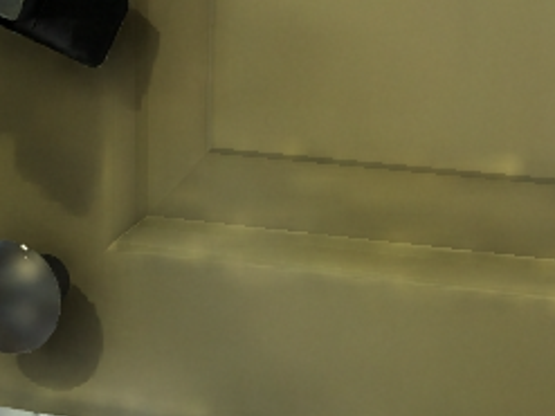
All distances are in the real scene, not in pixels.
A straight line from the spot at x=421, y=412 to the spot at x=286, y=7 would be 11.0 cm long.
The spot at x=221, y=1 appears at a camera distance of 43.5 cm.
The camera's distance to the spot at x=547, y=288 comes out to 41.9 cm.
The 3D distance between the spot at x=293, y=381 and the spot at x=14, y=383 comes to 8.6 cm.
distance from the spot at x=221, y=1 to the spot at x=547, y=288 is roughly 11.2 cm
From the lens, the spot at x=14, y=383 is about 48.4 cm away.
